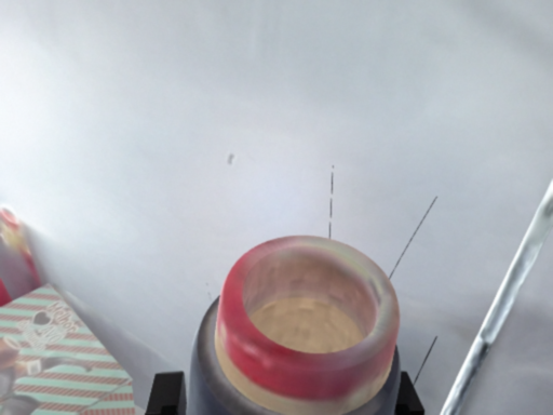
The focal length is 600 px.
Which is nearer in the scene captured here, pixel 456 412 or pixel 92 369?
pixel 456 412

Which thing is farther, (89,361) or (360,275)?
(89,361)

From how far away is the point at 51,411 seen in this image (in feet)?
1.431

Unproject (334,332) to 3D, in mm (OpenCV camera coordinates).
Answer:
(16, 34, 161)

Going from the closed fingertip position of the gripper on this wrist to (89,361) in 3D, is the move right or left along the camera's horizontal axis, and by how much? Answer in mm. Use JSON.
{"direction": "left", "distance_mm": 149}

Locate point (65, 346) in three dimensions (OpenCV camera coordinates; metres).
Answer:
(-0.169, 0.111, 0.479)

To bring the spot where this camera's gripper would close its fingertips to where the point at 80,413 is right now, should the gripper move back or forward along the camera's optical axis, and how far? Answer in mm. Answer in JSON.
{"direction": "forward", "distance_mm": 259}

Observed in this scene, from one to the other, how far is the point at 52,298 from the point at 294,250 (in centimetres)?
42.6

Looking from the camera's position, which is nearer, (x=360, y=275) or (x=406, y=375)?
(x=360, y=275)

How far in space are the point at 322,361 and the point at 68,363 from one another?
15.71 inches

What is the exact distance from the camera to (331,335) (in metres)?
0.163

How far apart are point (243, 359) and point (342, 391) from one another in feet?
0.070

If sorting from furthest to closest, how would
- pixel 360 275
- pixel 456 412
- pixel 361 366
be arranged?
pixel 456 412, pixel 360 275, pixel 361 366

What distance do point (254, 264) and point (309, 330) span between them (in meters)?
0.037

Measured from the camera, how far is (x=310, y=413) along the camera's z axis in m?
0.124

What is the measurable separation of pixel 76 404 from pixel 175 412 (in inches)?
12.78

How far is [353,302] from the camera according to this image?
14.8cm

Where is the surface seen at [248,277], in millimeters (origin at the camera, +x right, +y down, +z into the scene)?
(-6, 16, 136)

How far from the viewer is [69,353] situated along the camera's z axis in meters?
0.474

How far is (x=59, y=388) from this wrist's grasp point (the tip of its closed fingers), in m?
0.329

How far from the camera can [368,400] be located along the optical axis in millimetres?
130

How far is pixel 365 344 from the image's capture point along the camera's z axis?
0.402 feet

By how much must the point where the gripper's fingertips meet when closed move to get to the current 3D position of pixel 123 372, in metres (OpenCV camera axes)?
(-0.121, 0.073, 0.288)

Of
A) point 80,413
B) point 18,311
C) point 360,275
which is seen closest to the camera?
point 360,275

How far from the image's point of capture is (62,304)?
0.511m

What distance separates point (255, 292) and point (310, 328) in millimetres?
27

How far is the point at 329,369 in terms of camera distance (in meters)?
0.118
